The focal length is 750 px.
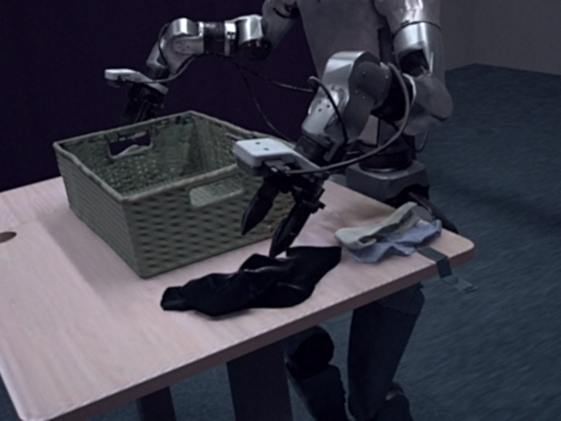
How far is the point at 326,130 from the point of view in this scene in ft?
2.835

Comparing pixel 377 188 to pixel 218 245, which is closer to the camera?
pixel 218 245

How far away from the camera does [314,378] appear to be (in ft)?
4.960

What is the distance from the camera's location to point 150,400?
5.144ft

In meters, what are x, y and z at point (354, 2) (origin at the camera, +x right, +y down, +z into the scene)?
(0.109, -0.305, 1.103)

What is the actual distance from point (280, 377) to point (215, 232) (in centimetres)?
21.4

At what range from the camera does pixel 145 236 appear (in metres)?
0.986

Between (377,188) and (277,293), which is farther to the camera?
(377,188)

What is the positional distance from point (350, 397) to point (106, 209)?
0.536 meters

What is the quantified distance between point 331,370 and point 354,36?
70.5 cm

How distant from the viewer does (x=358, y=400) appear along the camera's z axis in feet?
4.148

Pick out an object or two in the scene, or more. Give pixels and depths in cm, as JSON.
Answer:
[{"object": "pale olive-grey sock", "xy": [353, 237], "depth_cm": 98.4}, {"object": "blue-grey sock", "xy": [410, 240], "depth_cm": 98.8}, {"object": "black sock", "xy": [242, 286], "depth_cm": 89.6}]

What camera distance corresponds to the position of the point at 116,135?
131.3cm

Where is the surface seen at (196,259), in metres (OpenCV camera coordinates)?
(-0.116, 0.068, 1.031)

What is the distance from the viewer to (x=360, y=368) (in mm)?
1240

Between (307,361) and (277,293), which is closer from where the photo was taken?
(277,293)

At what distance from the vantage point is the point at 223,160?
1316 millimetres

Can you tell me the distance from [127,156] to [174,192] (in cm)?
38.1
